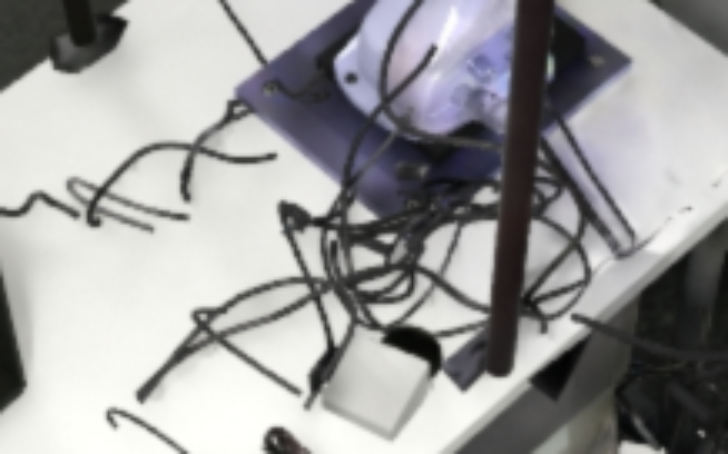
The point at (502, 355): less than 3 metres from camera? yes
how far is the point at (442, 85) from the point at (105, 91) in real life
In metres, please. 0.35
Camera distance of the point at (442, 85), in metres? 1.94
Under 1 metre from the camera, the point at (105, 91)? no
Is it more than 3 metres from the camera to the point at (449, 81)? no
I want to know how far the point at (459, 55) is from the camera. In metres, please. 1.92
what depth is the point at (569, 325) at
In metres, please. 1.86
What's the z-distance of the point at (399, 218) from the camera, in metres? 1.90
